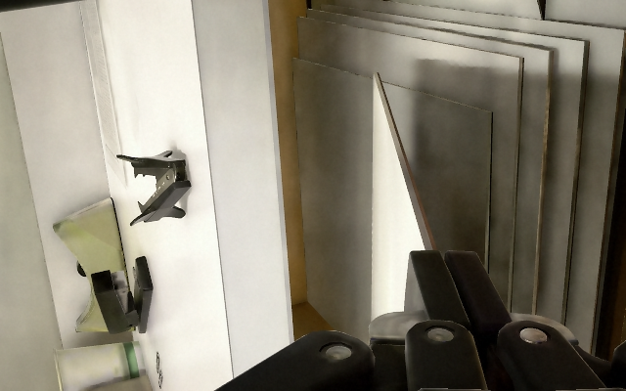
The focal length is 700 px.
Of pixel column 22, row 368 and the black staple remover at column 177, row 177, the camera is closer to the black staple remover at column 177, row 177.
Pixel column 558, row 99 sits 322 mm from the camera.
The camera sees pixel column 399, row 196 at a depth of 252 mm.
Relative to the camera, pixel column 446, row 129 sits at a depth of 394 mm.
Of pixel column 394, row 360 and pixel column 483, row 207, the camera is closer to pixel column 394, row 360.
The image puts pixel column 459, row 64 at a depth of 377 mm.
